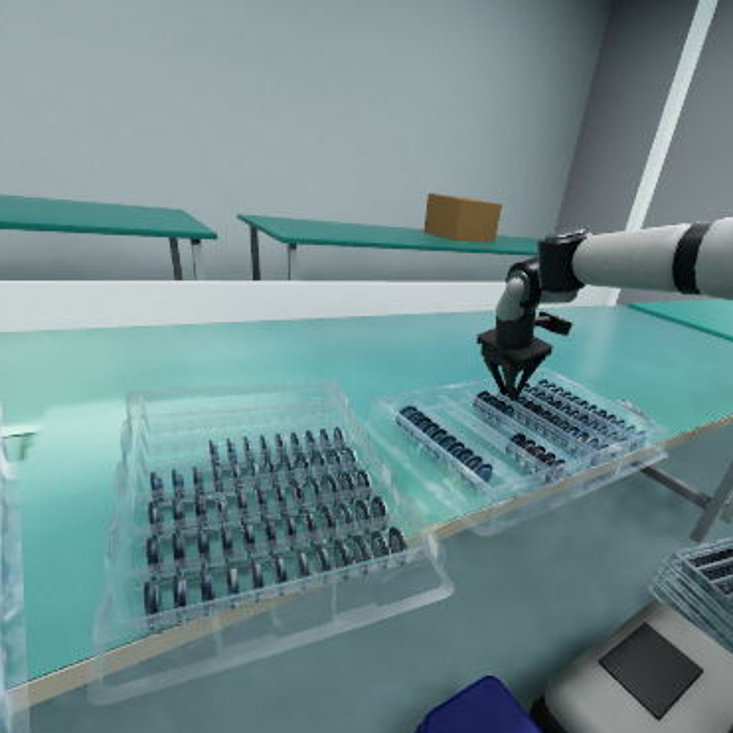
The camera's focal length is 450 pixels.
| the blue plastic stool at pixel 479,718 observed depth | 71.9 cm |
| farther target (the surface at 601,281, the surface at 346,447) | the surface at 346,447 |
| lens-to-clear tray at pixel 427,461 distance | 58.1 cm |
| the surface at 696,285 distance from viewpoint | 38.0 cm |
